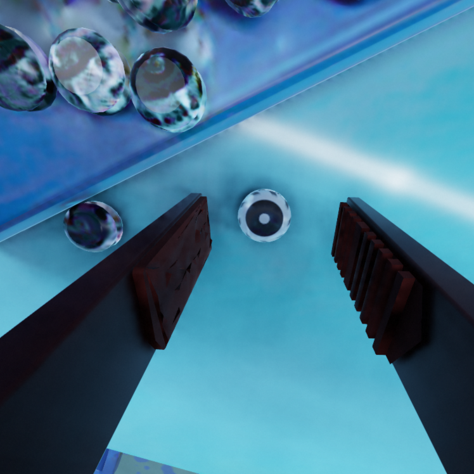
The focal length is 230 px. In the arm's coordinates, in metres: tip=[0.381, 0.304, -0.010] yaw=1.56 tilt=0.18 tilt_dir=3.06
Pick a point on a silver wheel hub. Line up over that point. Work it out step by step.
Silver wheel hub: at (258, 211)
Going straight down, the gripper lands at: (271, 218)
Error right in the picture ≈ -0.005 m
Error up in the picture ≈ 0.002 m
Picture right, in the arm's axes = (cos(yaw), sin(yaw)) = (cos(1.56), sin(1.56)) = (0.011, 1.000)
Picture up, in the arm's axes = (-sin(yaw), cos(yaw)) = (-1.000, 0.011)
Move = error right × picture right + error up × picture up = -0.005 × (0.011, 1.000) + 0.002 × (-1.000, 0.011) = (-0.002, -0.005) m
Target = tip + move = (0.381, 0.304) + (-0.002, -0.005) = (0.379, 0.299) m
Length of the move = √((-0.002)² + (-0.005)²) = 0.005 m
Lined up before moving (within 0.02 m)? 0.005 < 0.02, so yes
